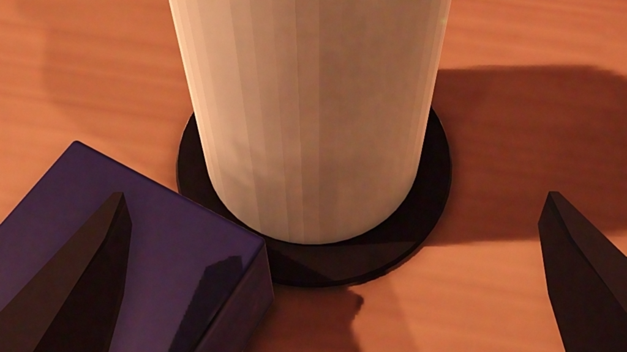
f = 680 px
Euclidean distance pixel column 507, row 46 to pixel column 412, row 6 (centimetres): 13.6
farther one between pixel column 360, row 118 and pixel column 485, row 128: pixel column 485, row 128
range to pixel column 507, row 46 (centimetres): 26.0
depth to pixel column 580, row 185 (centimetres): 23.0
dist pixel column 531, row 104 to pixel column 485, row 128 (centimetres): 2.1
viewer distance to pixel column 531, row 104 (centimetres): 24.6
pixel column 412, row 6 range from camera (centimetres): 13.6
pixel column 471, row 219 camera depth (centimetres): 22.4
